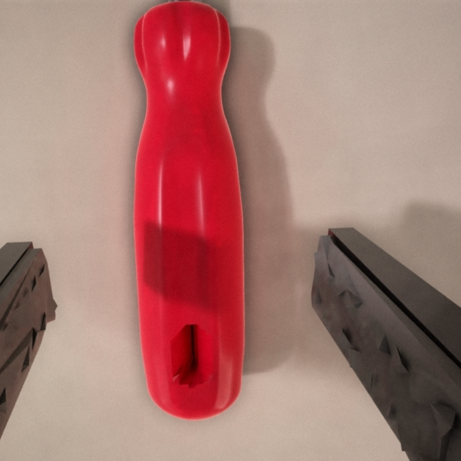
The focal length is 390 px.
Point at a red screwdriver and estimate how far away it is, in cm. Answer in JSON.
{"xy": [192, 271], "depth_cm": 9.3}
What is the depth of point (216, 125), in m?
0.091
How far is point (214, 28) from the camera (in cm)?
8.6
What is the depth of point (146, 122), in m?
0.095
